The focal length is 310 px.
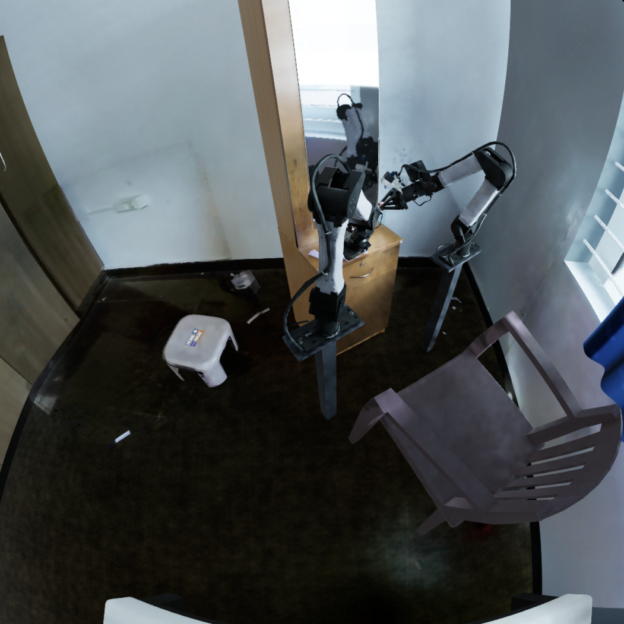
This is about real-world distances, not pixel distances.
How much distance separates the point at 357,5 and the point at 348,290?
104.4cm

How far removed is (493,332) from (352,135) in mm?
813

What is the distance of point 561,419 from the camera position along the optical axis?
0.675 metres

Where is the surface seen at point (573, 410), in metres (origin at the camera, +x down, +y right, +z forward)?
(0.270, 0.730, 0.612)

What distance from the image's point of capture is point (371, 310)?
1.414 metres

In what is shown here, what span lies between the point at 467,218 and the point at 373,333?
80.0 cm

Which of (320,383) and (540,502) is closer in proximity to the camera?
(540,502)

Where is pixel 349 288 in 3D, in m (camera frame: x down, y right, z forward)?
(-0.094, 0.151, 1.221)

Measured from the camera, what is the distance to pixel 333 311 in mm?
790

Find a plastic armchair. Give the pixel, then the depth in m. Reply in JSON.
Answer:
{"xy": [462, 475], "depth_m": 0.569}

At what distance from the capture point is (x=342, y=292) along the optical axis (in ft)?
2.578

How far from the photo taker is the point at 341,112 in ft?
2.794

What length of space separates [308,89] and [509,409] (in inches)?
47.41

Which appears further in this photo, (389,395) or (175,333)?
(175,333)

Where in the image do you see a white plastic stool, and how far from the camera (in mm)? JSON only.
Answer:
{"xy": [196, 335], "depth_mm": 1470}

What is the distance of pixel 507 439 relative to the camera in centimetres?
80.4

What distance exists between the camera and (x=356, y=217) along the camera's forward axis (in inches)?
32.14

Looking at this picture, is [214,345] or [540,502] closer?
[540,502]

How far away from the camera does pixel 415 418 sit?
26.54 inches
